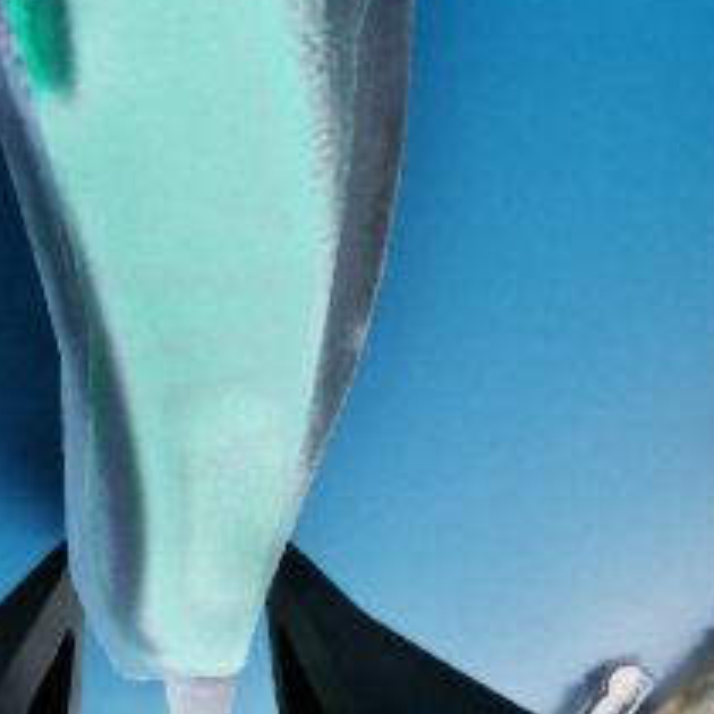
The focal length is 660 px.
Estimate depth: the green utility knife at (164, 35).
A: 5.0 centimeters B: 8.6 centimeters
A
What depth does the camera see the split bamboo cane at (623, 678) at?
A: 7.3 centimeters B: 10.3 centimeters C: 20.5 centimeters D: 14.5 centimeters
C
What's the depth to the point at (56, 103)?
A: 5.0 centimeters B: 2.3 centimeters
A
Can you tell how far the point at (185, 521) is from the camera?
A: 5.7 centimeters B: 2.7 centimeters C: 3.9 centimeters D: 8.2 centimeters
D
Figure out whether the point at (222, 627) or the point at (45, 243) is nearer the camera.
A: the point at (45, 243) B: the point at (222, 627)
A
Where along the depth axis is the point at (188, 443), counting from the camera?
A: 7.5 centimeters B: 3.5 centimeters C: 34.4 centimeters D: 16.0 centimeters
A
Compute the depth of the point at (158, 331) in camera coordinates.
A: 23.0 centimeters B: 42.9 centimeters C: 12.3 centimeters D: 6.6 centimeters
D
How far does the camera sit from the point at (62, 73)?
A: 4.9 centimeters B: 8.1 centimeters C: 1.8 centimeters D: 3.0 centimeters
A
